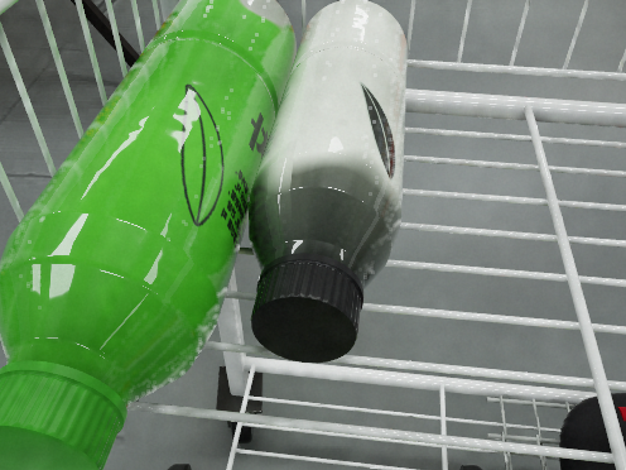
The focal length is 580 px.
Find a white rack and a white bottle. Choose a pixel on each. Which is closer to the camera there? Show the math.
White rack: pixel (239, 401), depth ≈ 52.9 cm
White bottle: pixel (343, 188), depth ≈ 17.5 cm
Depths: 17.5 < 52.9
Answer: white bottle
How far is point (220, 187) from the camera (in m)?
0.177
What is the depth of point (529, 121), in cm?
29.5
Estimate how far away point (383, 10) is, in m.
0.269
